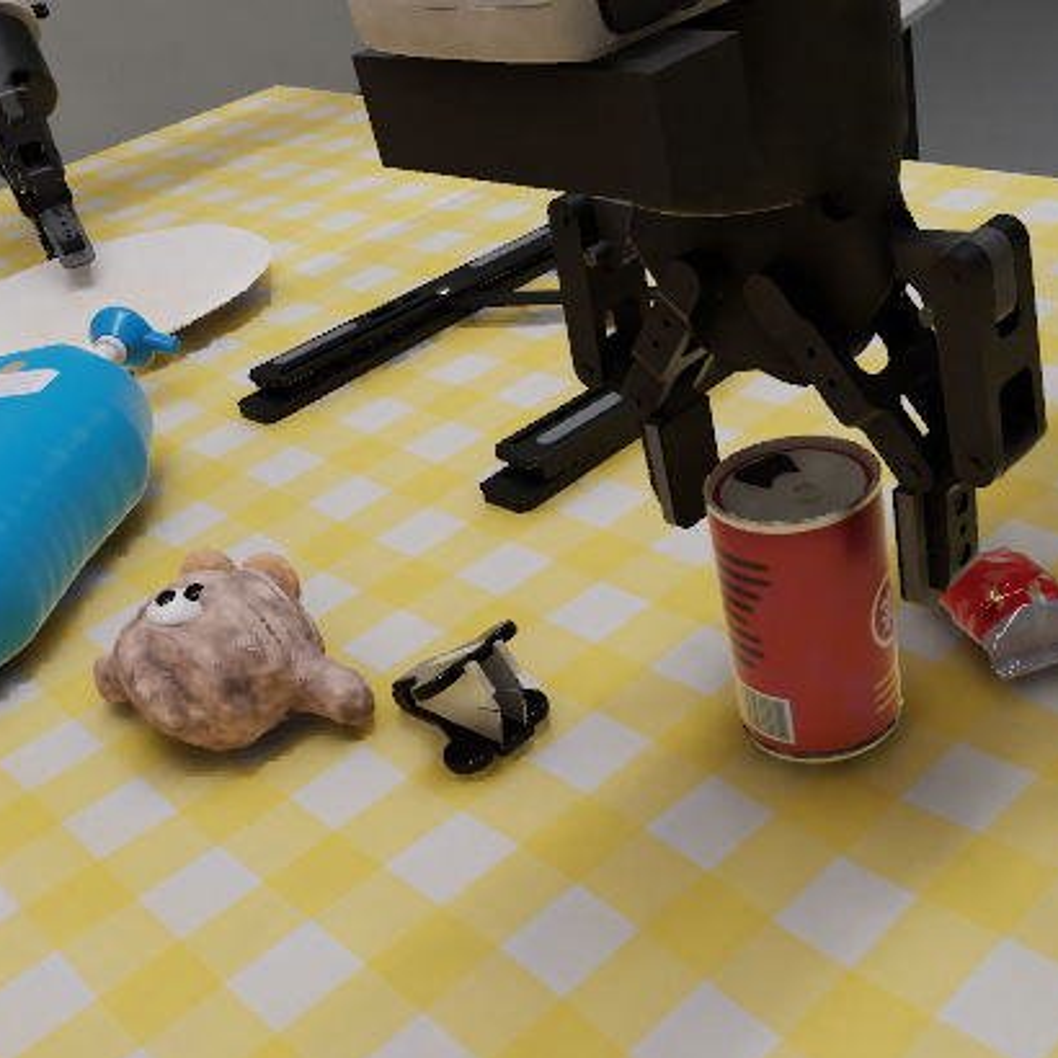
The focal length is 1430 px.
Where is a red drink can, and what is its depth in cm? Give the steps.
Position in the image: (759, 499)
Endpoints: (785, 436), (835, 760)
Apparent size = sqrt((835 - 785)**2 + (760 - 436)**2) = 328 px
Physical size ~ 9.8 cm
Distance from the camera = focal length * physical size / apparent size = 1430 * 9.8 / 328 = 42.7 cm
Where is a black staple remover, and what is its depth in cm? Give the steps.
Position in the image: (445, 700)
Endpoints: (449, 650), (503, 758)
Apparent size = sqrt((503 - 449)**2 + (758 - 650)**2) = 121 px
Physical size ~ 4.0 cm
Distance from the camera = focal length * physical size / apparent size = 1430 * 4.0 / 121 = 47.3 cm
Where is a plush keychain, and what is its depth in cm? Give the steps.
Position in the image: (189, 661)
Endpoints: (184, 740), (304, 607)
Apparent size = sqrt((304 - 184)**2 + (740 - 607)**2) = 179 px
Physical size ~ 6.0 cm
Distance from the camera = focal length * physical size / apparent size = 1430 * 6.0 / 179 = 47.9 cm
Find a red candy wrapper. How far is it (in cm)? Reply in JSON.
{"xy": [992, 594], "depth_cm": 45.8}
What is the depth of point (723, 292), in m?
0.372
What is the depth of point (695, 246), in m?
0.369
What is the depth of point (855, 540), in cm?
39.3
